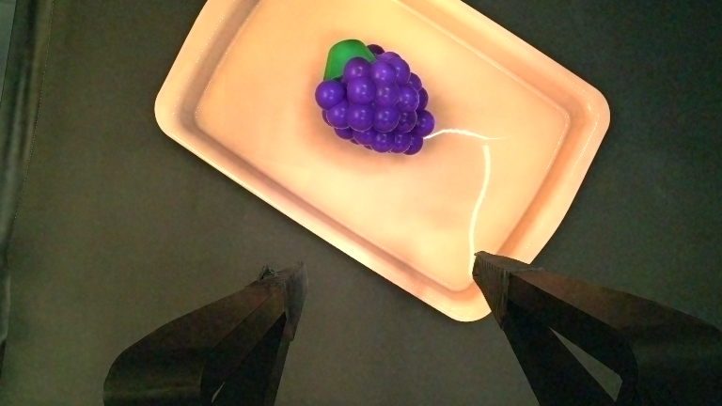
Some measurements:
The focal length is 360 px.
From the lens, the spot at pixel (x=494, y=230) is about 20.2 centimeters away.
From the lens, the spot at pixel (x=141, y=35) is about 20.7 centimeters away.
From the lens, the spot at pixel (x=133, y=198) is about 20.5 centimeters away.
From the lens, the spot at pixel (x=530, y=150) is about 20.3 centimeters away.
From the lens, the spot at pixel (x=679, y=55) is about 20.7 centimeters away.
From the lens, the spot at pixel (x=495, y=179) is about 20.3 centimeters away.
